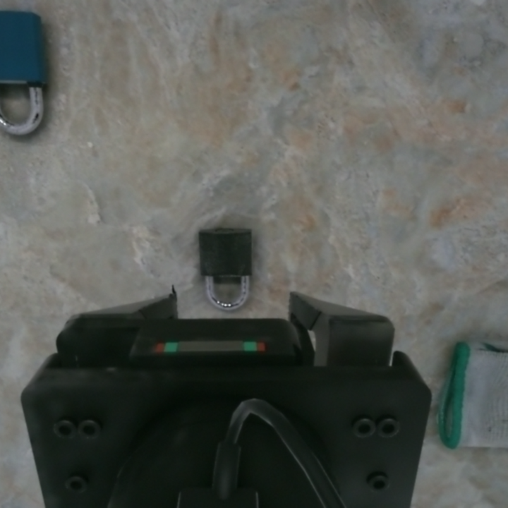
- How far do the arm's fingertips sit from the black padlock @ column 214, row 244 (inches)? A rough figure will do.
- About 2 inches.
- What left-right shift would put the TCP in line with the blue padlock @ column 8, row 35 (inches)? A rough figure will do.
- Left: 5 inches.
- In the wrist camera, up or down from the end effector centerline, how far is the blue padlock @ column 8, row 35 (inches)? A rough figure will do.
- Up: 5 inches.
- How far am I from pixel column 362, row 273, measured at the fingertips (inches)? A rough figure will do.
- About 4 inches.
